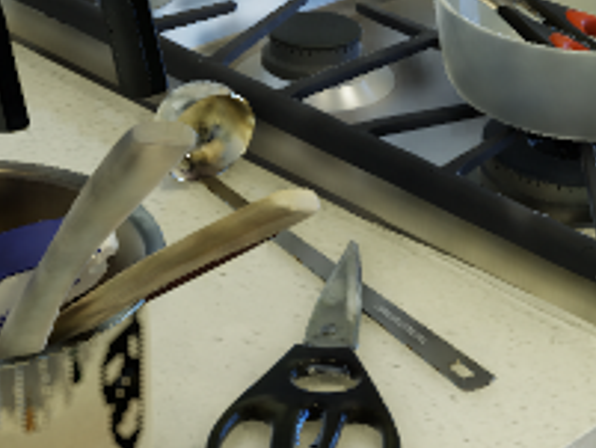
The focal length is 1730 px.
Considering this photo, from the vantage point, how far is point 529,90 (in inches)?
36.75

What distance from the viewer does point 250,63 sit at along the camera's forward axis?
121.0 centimetres

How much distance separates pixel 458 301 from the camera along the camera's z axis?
0.899 meters

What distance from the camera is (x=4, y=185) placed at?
2.628 ft

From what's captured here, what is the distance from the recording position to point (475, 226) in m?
0.923

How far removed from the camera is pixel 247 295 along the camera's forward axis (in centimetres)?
90.5

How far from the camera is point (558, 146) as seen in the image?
3.435 feet

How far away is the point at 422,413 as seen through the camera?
81.2cm

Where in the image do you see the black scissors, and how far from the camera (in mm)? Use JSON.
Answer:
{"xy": [283, 402], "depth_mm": 803}
